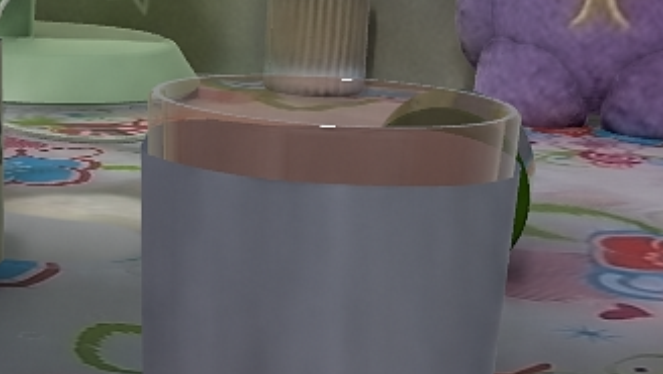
point-to-point distance pixel [267, 284]–the white cup at [312, 346] ... 1.3 cm
pixel [223, 67] to pixel [162, 55] dist ... 11.4 cm
the white cup at [312, 346] camera depth ... 29.1 cm
more distant of pixel [619, 237] / pixel [182, 249] ... Pixel [619, 237]
deeper object, pixel [81, 245] vs pixel [267, 284] ... Pixel [81, 245]
nearer item, pixel [223, 67] vs pixel [132, 342] ... Pixel [132, 342]
